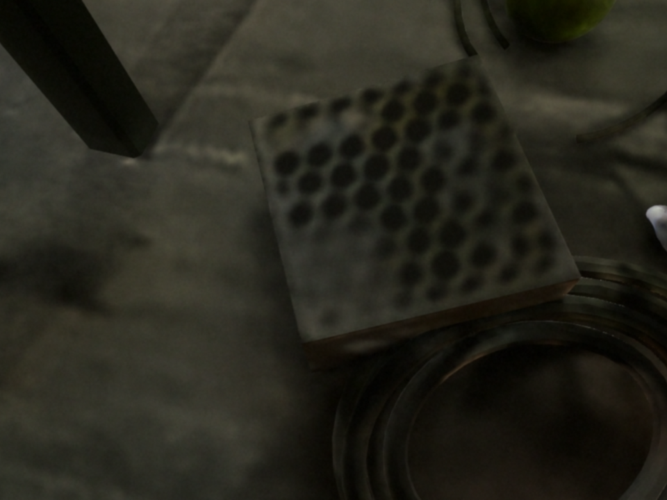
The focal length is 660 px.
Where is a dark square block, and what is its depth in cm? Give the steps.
Pixel: (421, 164)
Edges: (278, 248), (533, 174)
Span in pixels = √((533 − 278)² + (248 − 174)²) = 266 px
Physical span ≈ 13.2 cm
Distance from the camera = focal length × physical span / span in pixels = 660 × 13.2 / 266 = 32.8 cm
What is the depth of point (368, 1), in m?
0.465
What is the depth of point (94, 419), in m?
0.371
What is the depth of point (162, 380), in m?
0.376
